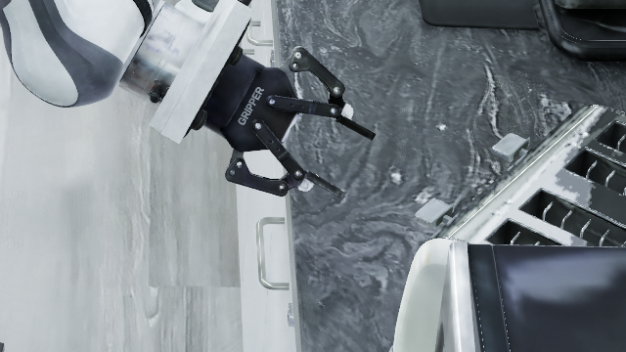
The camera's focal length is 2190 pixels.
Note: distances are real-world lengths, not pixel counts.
Tell me the distance between pixel 321,226 and pixel 515,232. Tell me briefly. My estimate is 0.29 m.
How far from pixel 473,90 is pixel 264,125? Tell me briefly. Around 0.31 m.
I'm wondering how far pixel 3,237 is from pixel 22,325. Tell me briefly. They're about 0.20 m apart.
Tell me how far into the scene pixel 22,325 sits, measured from the camera. Tell me briefly. 3.17 m.
